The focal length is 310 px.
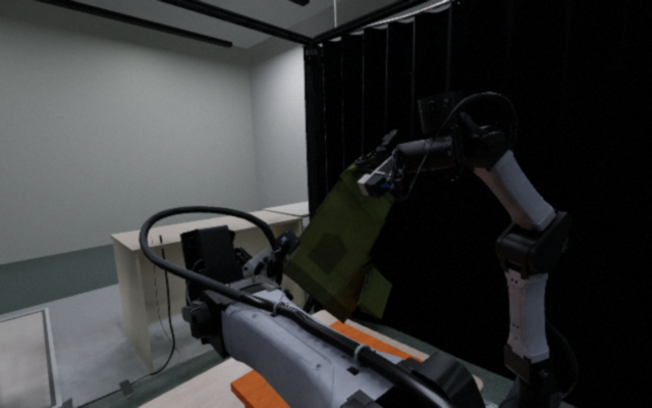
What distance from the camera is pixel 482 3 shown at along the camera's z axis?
1.630 meters

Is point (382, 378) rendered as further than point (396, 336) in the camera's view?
No

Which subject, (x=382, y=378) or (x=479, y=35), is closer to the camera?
(x=382, y=378)

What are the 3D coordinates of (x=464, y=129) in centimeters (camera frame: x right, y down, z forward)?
(24.1, -13.1, 53.4)

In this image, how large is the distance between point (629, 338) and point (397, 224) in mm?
1227

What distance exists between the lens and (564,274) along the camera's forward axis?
4.857 feet

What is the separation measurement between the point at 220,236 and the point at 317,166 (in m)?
1.689

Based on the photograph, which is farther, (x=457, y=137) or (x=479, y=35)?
(x=479, y=35)

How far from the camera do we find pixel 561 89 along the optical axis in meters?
1.440

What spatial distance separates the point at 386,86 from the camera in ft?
6.636

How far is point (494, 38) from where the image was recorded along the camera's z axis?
1617mm

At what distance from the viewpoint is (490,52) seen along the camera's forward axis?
1.635 m

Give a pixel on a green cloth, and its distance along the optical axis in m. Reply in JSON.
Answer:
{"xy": [341, 278], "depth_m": 0.703}

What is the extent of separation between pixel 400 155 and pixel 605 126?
4.512 ft

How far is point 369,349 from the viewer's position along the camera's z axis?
189mm

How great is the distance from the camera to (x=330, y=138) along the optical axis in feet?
7.627

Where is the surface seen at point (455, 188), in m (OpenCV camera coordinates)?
(0.757, -0.092, 1.783)

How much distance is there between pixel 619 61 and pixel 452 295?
1369 mm
